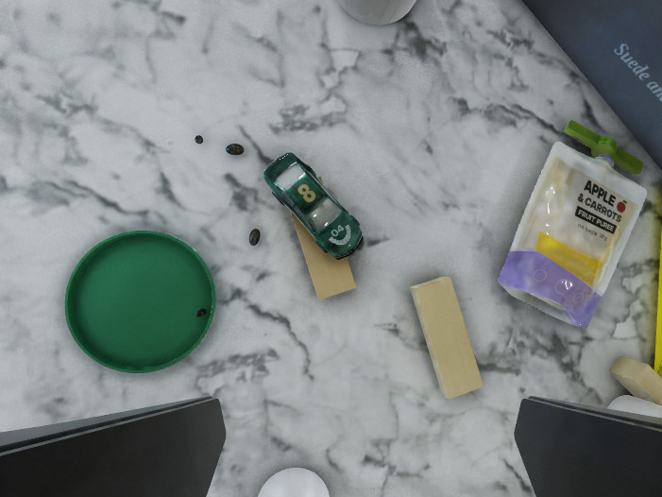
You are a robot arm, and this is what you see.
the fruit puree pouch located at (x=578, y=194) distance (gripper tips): 24 cm
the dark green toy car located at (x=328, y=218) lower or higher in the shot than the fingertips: higher
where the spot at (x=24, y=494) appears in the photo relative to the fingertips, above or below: below
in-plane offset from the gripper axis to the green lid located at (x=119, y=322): left: 15 cm / down: 9 cm
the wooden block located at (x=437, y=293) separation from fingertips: 19 cm
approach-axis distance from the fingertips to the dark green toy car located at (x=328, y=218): 17 cm
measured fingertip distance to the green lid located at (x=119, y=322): 23 cm
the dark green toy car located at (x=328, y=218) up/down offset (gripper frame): down: 3 cm
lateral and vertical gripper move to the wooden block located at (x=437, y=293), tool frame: right: 5 cm / down: 8 cm
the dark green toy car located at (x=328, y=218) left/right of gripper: left
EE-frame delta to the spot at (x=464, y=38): right: 7 cm / up: 7 cm / forward: 27 cm
